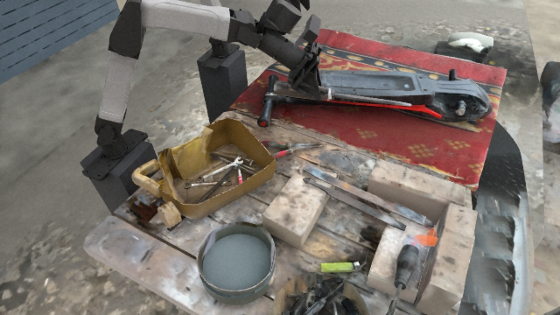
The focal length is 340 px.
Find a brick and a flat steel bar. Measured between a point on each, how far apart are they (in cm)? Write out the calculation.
Brick: at (295, 222), depth: about 72.3 cm
Flat steel bar: at (417, 219), depth: about 73.1 cm
Offset in the image plane: about 26.2 cm
Depth offset = 73.1 - 72.3 = 0.8 cm
Total distance = sqrt(offset in the image plane^2 + depth offset^2) = sqrt(26.2^2 + 0.8^2) = 26.2 cm
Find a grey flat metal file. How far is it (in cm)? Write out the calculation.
Pixel: (368, 210)
Opposite edges: (303, 178), (404, 228)
Apparent span = sqrt((404 - 303)^2 + (228 - 178)^2) = 113 px
Physical span: about 24.6 cm
Depth = focal length * physical span / apparent span = 340 * 24.6 / 113 = 74.0 cm
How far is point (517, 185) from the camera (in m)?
1.244
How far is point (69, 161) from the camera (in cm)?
205.2
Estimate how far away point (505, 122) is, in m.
2.192
